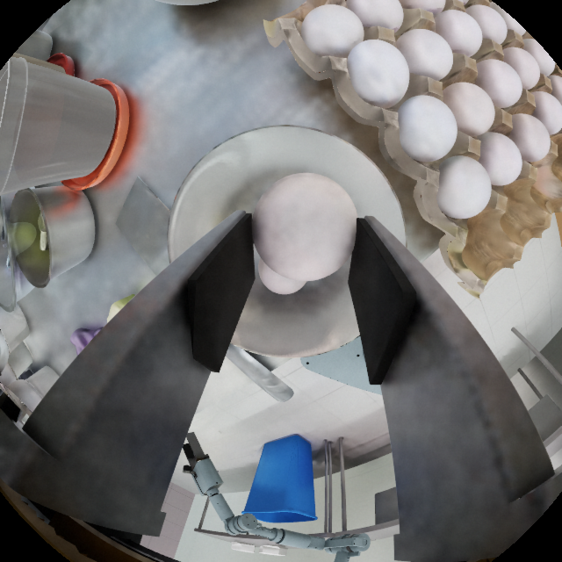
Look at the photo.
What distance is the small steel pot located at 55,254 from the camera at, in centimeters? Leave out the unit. 18.6
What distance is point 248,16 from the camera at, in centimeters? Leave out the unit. 14.1
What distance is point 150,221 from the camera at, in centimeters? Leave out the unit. 23.7
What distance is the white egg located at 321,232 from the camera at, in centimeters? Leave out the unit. 7.4
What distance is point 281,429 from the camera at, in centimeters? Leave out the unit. 164.3
